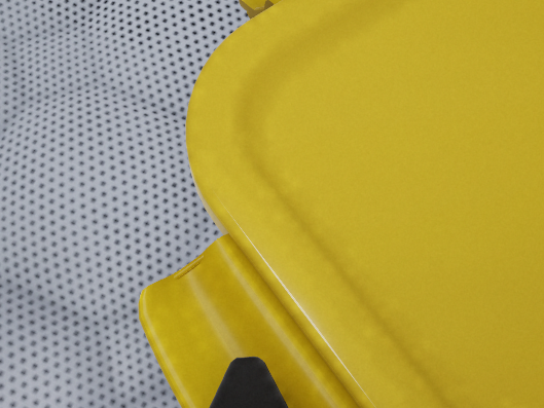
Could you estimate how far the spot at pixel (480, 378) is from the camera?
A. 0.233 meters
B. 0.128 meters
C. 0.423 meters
B. 0.128 meters

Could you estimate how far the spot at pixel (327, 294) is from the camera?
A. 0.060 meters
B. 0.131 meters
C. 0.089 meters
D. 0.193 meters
B. 0.131 meters

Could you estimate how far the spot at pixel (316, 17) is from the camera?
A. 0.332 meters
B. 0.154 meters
B. 0.154 meters

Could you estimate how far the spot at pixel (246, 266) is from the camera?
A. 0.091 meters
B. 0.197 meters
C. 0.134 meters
C. 0.134 meters

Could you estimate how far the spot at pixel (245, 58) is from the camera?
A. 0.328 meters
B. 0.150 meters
B. 0.150 meters

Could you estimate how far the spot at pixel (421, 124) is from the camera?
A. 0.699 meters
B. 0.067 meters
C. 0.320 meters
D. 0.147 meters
D. 0.147 meters

